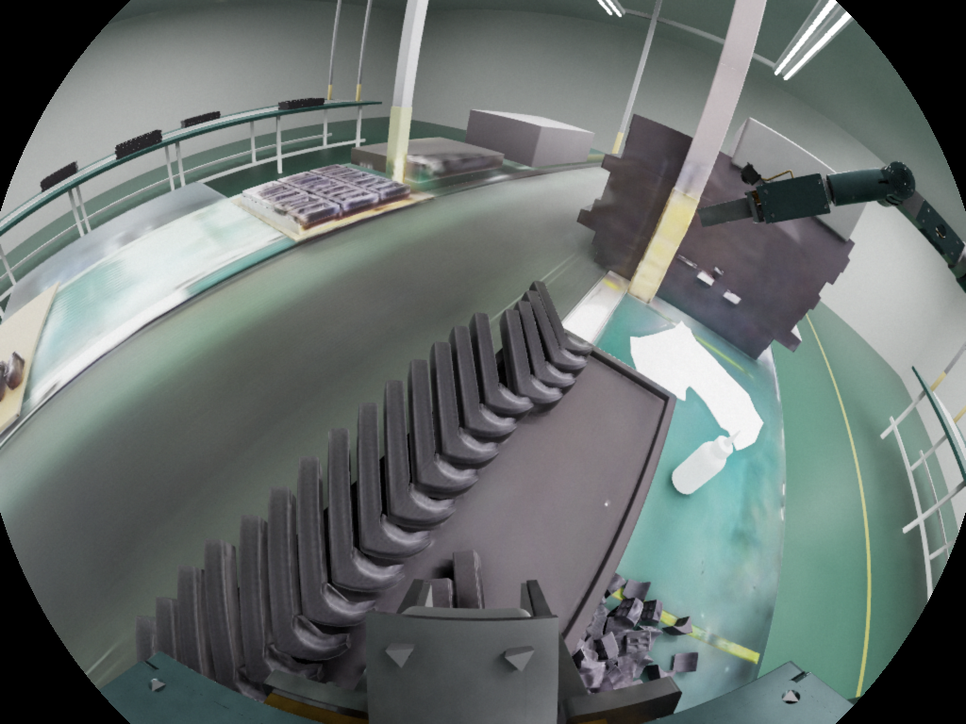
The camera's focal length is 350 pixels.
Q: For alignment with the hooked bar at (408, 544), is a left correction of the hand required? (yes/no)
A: Yes
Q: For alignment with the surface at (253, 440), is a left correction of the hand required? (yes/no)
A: Yes
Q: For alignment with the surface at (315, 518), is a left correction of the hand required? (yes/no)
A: Yes
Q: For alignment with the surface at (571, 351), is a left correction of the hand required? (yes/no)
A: No
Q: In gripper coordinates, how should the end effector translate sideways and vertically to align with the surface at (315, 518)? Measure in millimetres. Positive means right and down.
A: [-85, -19]
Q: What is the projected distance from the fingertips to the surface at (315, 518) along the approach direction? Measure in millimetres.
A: 39
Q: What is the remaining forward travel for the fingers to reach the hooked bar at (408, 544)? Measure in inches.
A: 1.9
